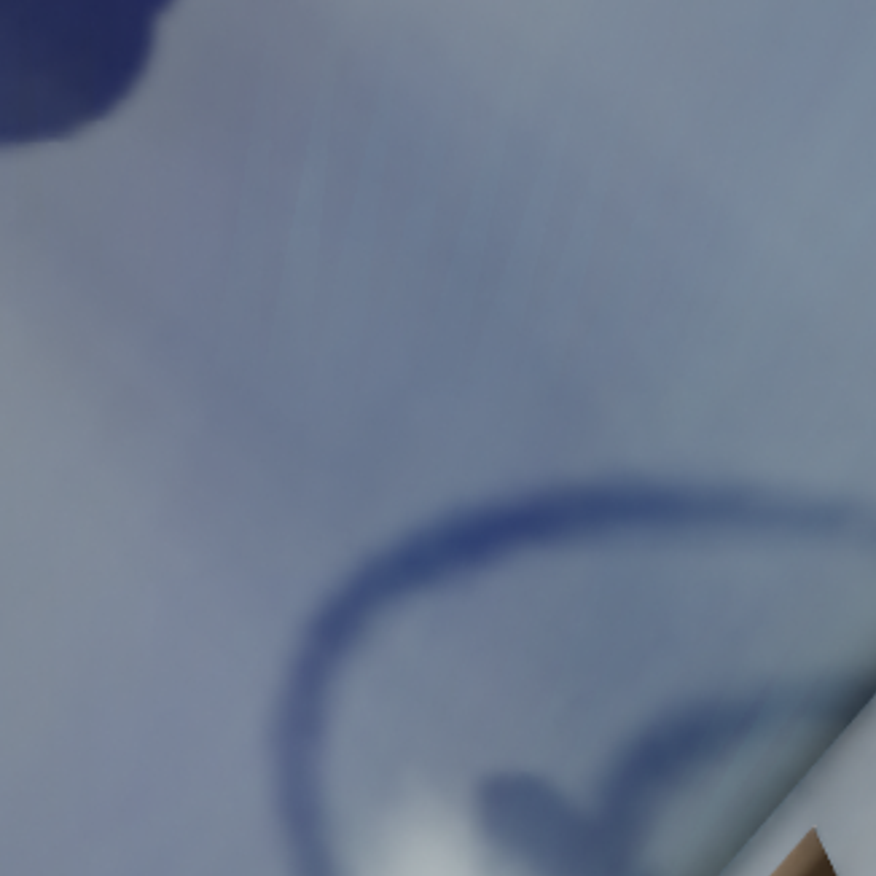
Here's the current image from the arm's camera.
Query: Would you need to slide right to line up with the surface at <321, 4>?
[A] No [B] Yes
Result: B
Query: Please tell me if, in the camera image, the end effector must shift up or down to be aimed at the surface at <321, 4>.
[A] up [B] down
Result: A
